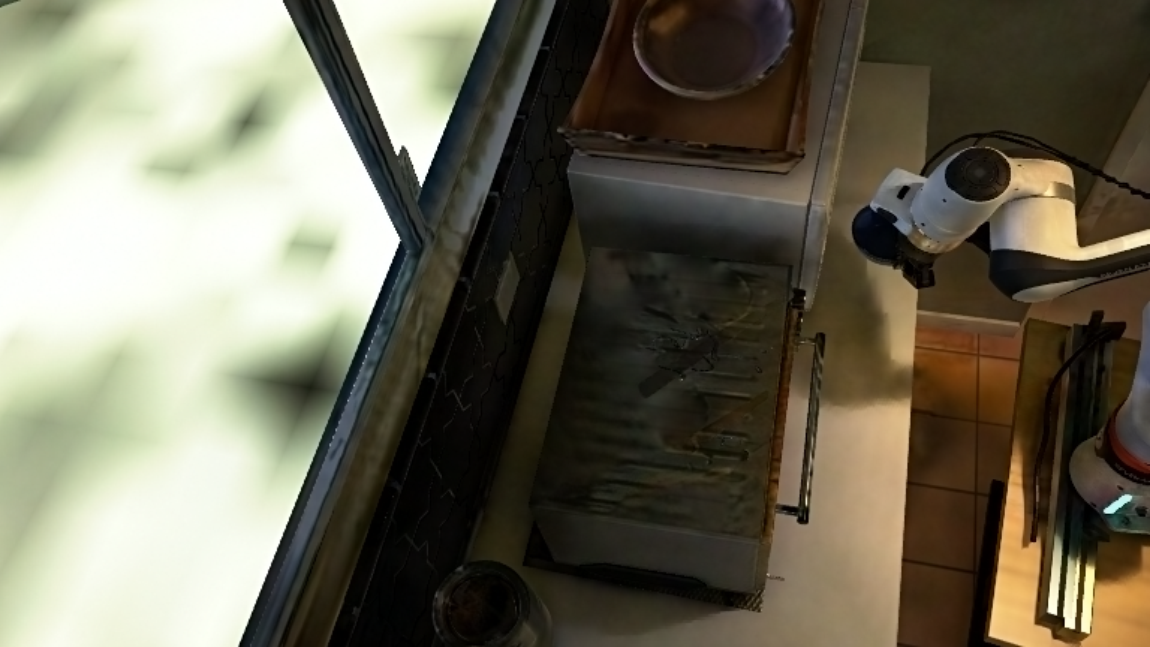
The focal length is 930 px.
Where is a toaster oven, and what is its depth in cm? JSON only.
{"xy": [631, 468], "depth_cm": 121.0}
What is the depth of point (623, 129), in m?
1.451
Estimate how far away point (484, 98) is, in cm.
148.3
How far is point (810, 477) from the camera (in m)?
1.192
